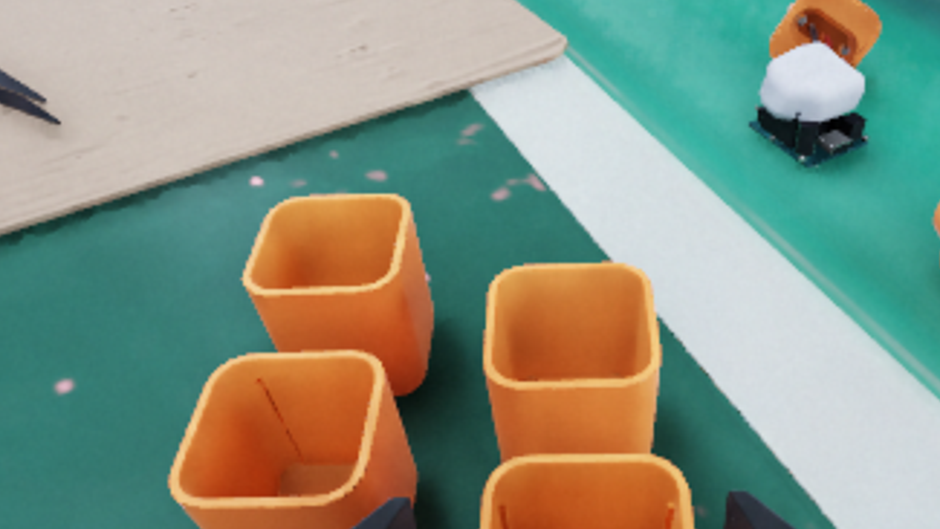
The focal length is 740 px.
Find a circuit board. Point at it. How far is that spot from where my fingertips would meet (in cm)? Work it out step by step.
Where the fingertips would meet: at (570, 527), depth ≈ 11.4 cm
Circuit board: at (791, 111), depth ≈ 22.8 cm
Ahead = object depth − fingertip depth = 22.8 − 11.4 = 11.4 cm
Right of the fingertips ≈ 7.0 cm
Down from the fingertips ≈ -10.1 cm
Total distance = √(ahead² + right² + down²) = √(11.4² + 7.0² + (-10.1)²) = 16.8 cm
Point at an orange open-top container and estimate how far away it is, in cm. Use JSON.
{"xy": [597, 495], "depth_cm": 12.4}
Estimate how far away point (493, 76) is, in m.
0.26
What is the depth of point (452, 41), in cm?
28.0
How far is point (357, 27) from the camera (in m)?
0.29
